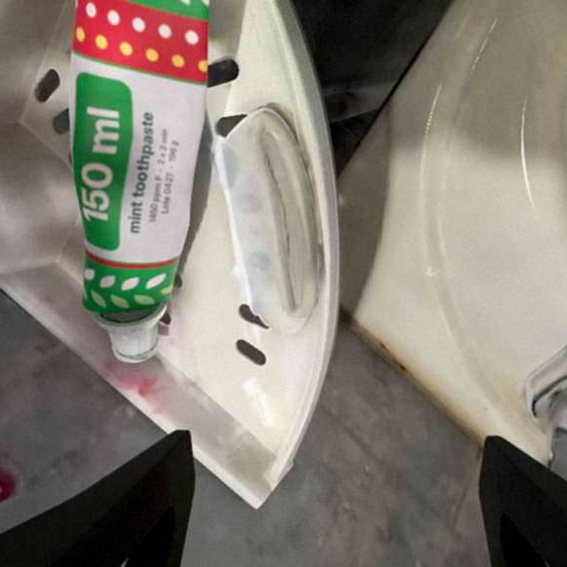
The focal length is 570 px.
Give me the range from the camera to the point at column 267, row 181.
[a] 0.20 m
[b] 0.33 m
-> a
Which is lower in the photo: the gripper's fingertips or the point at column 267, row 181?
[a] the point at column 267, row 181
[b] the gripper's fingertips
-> b
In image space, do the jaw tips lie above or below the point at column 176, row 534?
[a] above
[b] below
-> a
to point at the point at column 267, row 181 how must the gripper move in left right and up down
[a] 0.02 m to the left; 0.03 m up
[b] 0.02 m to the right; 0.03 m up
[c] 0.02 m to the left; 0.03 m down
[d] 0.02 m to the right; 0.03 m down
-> a
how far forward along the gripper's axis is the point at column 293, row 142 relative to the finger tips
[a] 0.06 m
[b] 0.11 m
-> b
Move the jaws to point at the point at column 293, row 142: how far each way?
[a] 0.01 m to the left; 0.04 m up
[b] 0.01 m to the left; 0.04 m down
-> a
